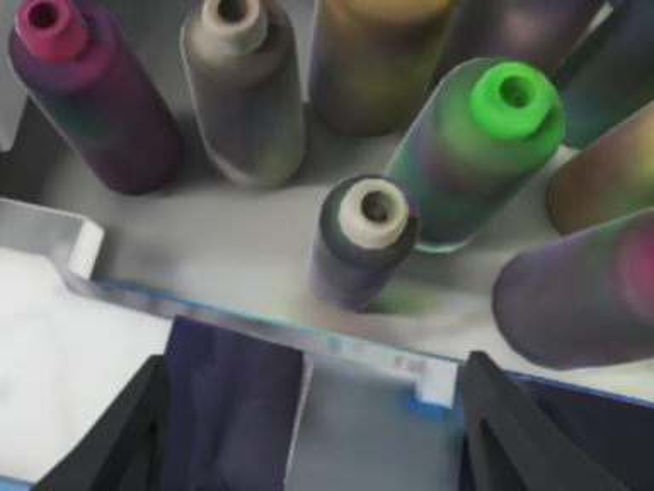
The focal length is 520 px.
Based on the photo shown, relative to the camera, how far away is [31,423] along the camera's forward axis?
0.203 meters

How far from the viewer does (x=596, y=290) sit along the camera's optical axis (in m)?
0.211

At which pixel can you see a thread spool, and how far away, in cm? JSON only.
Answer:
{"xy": [79, 46], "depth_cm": 20.1}

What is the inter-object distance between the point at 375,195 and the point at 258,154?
0.099 m

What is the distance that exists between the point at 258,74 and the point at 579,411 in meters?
1.046

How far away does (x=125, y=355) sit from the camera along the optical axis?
0.211 metres

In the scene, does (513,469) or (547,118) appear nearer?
(513,469)

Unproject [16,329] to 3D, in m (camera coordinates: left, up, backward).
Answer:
(0.131, -0.035, -0.211)

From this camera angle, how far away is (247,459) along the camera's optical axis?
19.7cm

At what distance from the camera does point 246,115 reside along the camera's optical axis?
0.232m

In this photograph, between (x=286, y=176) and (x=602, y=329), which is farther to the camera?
(x=286, y=176)

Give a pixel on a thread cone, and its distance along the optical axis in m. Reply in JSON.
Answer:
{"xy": [636, 280], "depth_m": 0.196}

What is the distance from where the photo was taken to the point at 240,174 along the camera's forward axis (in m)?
0.292

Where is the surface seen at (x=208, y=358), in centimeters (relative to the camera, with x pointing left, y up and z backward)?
(4.8, -4.5, -20.5)

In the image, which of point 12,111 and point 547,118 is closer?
point 547,118

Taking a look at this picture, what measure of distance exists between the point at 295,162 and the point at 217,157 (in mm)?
48

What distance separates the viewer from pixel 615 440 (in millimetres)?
1002

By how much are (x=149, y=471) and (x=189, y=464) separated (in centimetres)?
8.8

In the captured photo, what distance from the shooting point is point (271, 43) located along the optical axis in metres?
0.212
